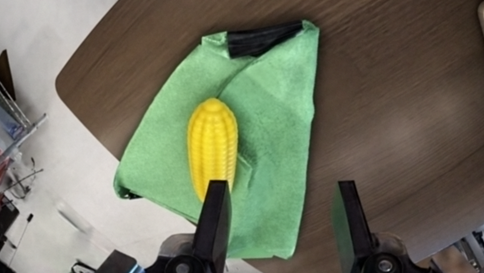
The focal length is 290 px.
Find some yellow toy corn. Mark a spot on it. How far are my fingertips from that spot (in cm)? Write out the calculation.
Where the fingertips would meet: pixel (281, 192), depth ≈ 11.7 cm
Yellow toy corn: pixel (219, 133), depth ≈ 17.5 cm
Forward = object depth − fingertip depth = 17.5 − 11.7 = 5.8 cm
Right of the fingertips ≈ -3.8 cm
Down from the fingertips ≈ -1.8 cm
Total distance = √(forward² + right² + down²) = √(5.8² + (-3.8)² + (-1.8)²) = 7.2 cm
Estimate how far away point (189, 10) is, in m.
0.180
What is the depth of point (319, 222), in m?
0.275
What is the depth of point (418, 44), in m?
0.192
